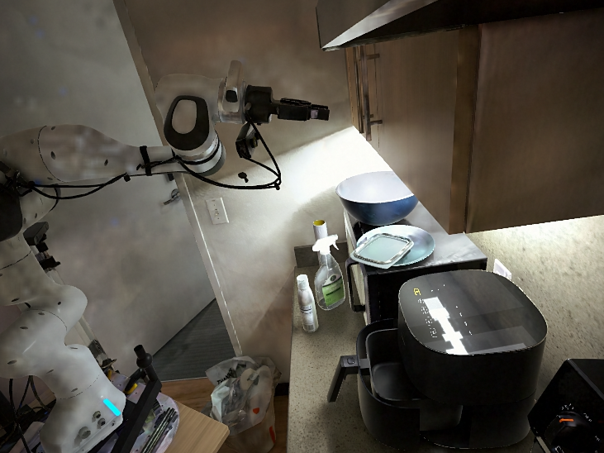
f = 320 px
Straight-line distance, the black air fryer near (455, 328) to the rubbish bag near (245, 400): one thousand one hundred six millimetres.
Straight-line distance, the spray can near (306, 299) to the clear spray bottle near (331, 290): one hundred forty-eight millimetres.
Straight-line distance, the spot at (213, 422) to the lunch box lid near (370, 253): six hundred fifty-three millimetres.
Straight-line distance, the dark blue bowl near (372, 191) to the spot at (501, 80): nine hundred millimetres.
Straight-line distance, the spot at (397, 393) to the cabinet door near (427, 88): seven hundred forty-one millimetres.
Straight-line distance, the spot at (142, 35) to the spot at (594, 378): one thousand four hundred three millimetres.
A straight line from the spot at (184, 398) to the spot at (184, 16) would be one thousand nine hundred sixty-six millimetres long.
Comparing the rubbish bag near (245, 400) and the black air fryer near (455, 328), the more distant object is the rubbish bag.
